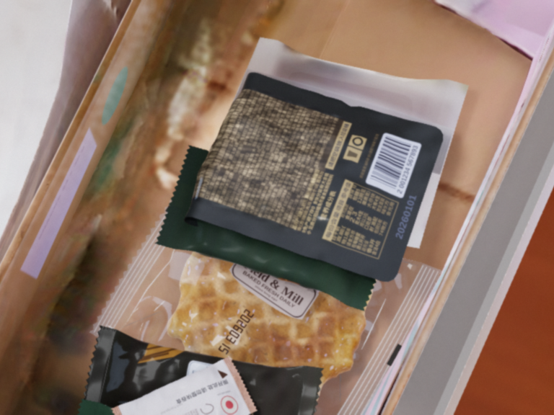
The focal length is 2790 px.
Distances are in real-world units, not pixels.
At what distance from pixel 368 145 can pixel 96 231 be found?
0.425ft

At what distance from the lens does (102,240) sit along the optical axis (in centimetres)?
124.3

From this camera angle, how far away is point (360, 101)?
4.043 ft

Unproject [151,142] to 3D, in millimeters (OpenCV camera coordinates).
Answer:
(-56, -29, 1254)

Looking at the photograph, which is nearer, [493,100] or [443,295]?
[443,295]

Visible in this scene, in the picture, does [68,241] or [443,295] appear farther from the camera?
[68,241]

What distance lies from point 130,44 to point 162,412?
0.157m

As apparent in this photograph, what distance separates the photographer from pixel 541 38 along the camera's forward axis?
123.4 cm

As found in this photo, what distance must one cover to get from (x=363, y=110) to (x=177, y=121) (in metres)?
0.087

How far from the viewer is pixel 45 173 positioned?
119.8 centimetres

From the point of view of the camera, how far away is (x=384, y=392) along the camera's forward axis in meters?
1.154

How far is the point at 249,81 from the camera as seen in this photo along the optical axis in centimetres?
123.3

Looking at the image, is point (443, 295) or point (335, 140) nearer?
point (443, 295)

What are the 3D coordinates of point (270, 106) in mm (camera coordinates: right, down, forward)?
(-3, -44, 1223)

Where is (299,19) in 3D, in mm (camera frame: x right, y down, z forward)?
(10, -85, 1268)

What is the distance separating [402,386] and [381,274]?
3.04 inches

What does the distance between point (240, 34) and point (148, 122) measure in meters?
0.059

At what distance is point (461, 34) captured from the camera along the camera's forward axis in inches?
49.91

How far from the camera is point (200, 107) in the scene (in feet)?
4.127

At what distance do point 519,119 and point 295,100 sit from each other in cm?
11.8

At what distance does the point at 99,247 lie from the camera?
1.243m
